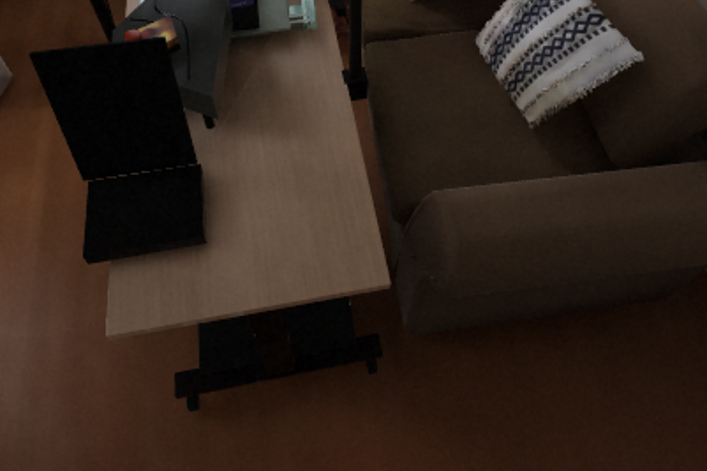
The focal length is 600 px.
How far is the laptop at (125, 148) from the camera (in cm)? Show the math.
Actual span ~ 46.0 cm
Edges: (97, 44), (152, 248)
Span in the image = sqrt((152 - 97)**2 + (248 - 44)**2) = 211 px
Depth = focal length * actual span / span in the image = 600 * 46.0 / 211 = 130.8 cm
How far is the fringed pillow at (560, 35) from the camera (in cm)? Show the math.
Actual span ~ 39.0 cm
Edges: (501, 88), (595, 4)
Span in the image = sqrt((595 - 501)**2 + (88 - 4)**2) = 126 px
Depth = focal length * actual span / span in the image = 600 * 39.0 / 126 = 185.7 cm
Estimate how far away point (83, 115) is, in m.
1.32
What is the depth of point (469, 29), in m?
2.25
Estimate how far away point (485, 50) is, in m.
2.07
